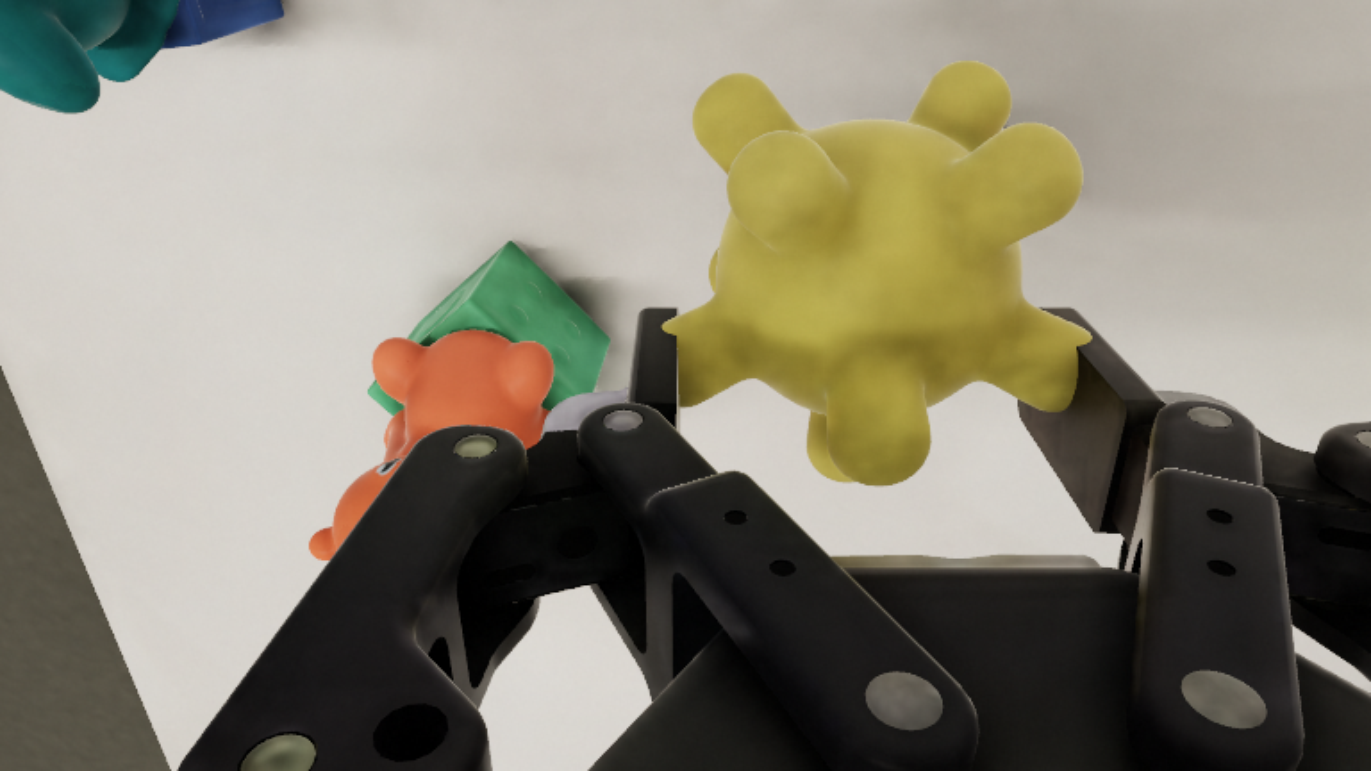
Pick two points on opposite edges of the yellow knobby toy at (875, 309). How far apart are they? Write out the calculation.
Physical size ≈ 5.5 cm
Endpoints: (865, 119), (885, 485)
Size in the image = sqrt((885 - 865)^2 + (485 - 119)^2) = 367 px
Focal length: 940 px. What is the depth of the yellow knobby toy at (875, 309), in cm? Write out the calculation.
Depth = focal length * physical size / size in the image = 940 * 5.5 / 367 = 14.1 cm
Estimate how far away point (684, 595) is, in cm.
10.1
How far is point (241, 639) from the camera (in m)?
0.459
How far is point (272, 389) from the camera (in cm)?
38.4
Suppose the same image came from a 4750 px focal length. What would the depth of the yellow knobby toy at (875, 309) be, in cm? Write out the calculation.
Depth = focal length * physical size / size in the image = 4750 * 5.5 / 367 = 71.2 cm
